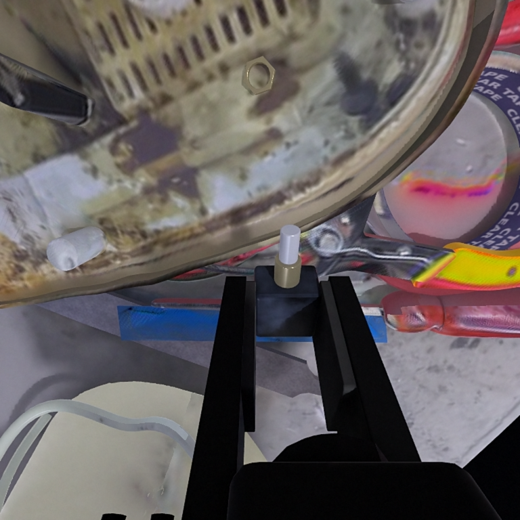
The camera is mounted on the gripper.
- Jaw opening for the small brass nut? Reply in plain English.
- The real-world width of the small brass nut is close to 1.1 centimeters.
